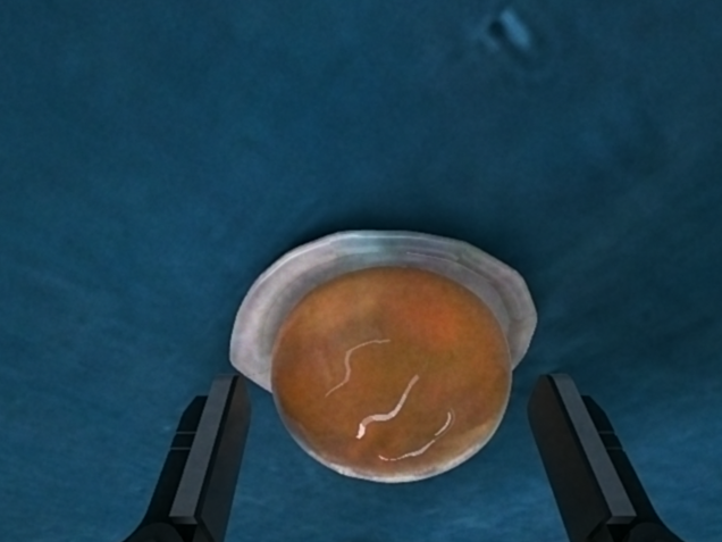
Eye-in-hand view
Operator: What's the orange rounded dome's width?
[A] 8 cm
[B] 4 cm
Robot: [A] 8 cm
